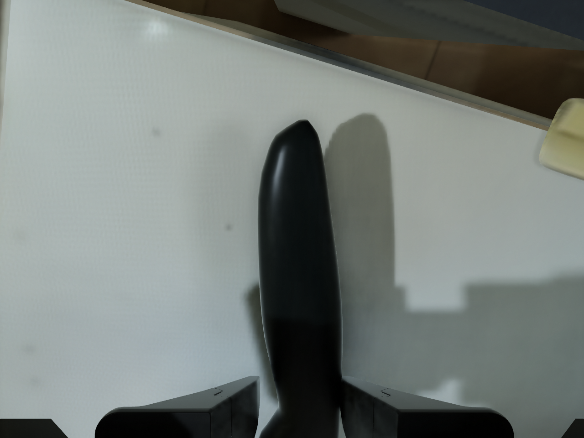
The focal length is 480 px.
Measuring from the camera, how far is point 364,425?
14.9 cm

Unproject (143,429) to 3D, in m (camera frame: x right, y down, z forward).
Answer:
(-0.037, 0.052, 0.119)

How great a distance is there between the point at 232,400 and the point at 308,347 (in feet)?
0.123

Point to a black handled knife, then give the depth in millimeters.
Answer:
[296,331], 165 millimeters

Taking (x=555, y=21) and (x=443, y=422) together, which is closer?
(x=443, y=422)

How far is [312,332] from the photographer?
0.543ft

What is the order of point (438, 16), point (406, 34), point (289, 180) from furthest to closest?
point (406, 34)
point (438, 16)
point (289, 180)

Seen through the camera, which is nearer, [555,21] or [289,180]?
[289,180]

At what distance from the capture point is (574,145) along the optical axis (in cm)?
17.6

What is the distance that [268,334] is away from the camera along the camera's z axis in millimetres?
169

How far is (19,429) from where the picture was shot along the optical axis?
0.110 meters

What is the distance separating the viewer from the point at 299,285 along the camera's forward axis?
158mm

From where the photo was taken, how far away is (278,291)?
15.9cm

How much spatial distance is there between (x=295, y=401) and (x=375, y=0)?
0.634 feet

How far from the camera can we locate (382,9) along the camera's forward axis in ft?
0.915

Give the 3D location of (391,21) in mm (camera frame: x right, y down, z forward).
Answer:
(70, -139, 341)

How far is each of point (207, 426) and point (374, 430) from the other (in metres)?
0.049

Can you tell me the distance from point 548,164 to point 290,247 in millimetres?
104
